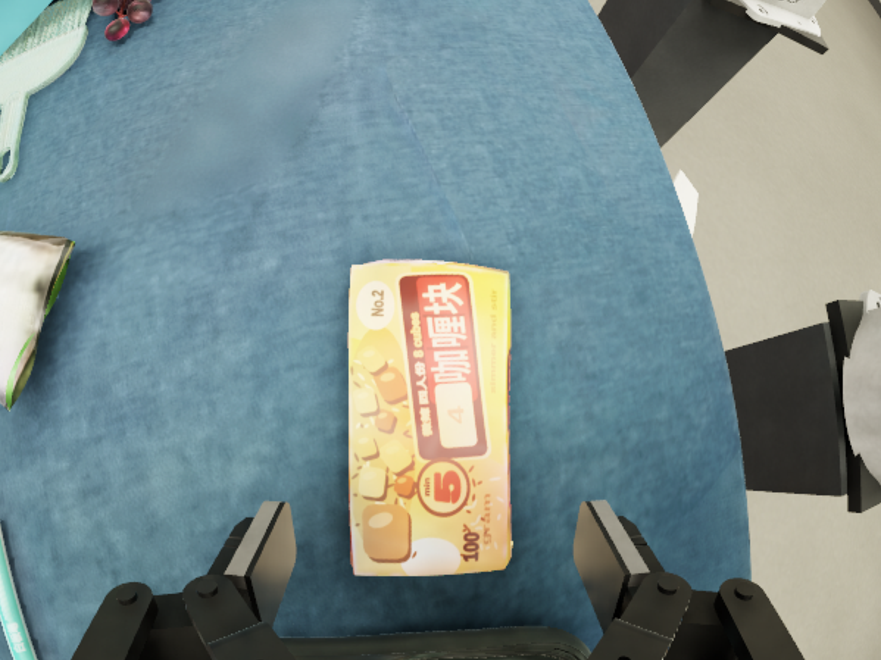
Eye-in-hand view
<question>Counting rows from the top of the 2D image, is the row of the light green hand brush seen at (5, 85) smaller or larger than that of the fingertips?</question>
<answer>smaller</answer>
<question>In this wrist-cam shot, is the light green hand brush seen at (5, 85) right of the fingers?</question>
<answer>no</answer>
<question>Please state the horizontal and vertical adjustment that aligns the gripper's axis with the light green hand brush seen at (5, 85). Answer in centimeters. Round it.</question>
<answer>32 cm left / 23 cm up</answer>
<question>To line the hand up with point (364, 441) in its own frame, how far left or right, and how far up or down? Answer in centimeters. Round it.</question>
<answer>3 cm left / 1 cm down</answer>
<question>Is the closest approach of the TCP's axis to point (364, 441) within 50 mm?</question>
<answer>yes</answer>
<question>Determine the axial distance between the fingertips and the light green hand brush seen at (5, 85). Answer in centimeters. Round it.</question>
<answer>approx. 16 cm</answer>
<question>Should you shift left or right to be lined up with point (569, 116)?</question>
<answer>right</answer>
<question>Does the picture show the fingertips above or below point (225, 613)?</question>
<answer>above</answer>
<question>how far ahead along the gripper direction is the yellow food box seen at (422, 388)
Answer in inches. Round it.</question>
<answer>approx. 4 in</answer>
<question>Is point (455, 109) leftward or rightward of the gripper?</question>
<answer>right</answer>
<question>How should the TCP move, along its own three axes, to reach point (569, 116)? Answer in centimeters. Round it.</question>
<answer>9 cm right / 17 cm up / 20 cm forward</answer>
